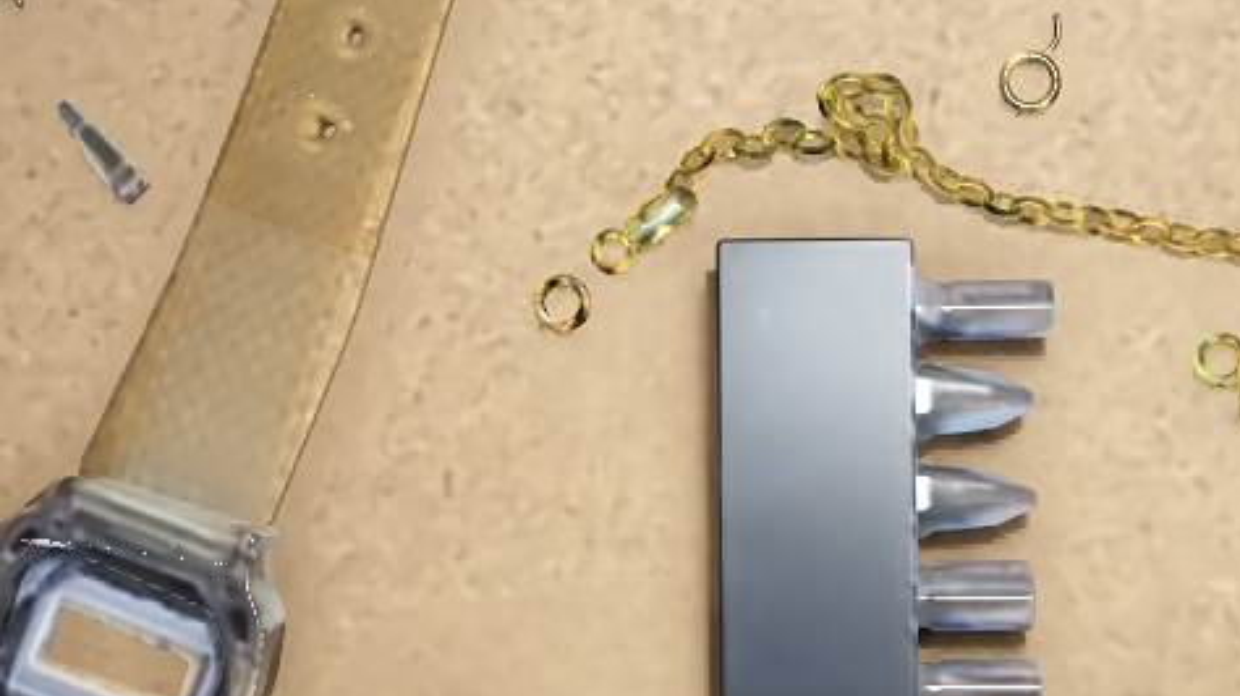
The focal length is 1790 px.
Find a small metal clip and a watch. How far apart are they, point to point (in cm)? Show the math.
Small metal clip: at (132, 181), depth ≈ 16.2 cm
Watch: at (265, 278), depth ≈ 16.0 cm
Gap in the image plane ≈ 1.5 cm
Depth gap = 16.2 − 16.0 = 0.2 cm
Total distance = √(gap in the image plane² + depth gap²) = √(1.5² + 0.2²) = 1.5 cm
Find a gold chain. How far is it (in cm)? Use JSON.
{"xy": [647, 221], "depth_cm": 15.9}
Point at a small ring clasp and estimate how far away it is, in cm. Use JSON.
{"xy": [1045, 103], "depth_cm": 16.1}
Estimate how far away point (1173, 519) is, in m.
0.162
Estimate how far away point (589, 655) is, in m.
0.163
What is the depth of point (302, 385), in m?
0.160
